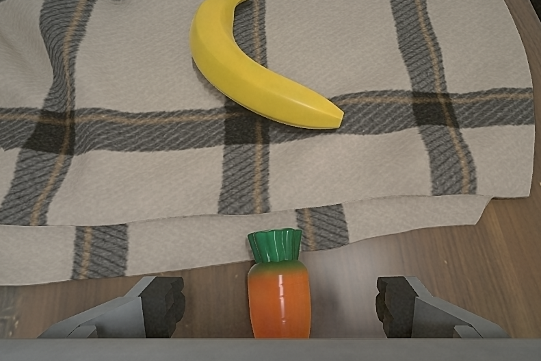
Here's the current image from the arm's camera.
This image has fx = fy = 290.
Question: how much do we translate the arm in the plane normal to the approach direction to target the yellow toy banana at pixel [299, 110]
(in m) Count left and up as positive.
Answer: [-0.010, 0.078]

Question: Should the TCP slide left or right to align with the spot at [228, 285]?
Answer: left

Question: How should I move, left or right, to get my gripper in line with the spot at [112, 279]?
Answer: left

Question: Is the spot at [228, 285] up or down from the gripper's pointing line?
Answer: down

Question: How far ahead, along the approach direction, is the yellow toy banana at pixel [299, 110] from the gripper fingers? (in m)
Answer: 0.111

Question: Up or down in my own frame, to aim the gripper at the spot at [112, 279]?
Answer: down

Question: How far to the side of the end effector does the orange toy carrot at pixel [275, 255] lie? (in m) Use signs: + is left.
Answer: 0.005

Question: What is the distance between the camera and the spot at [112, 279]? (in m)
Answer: 0.207

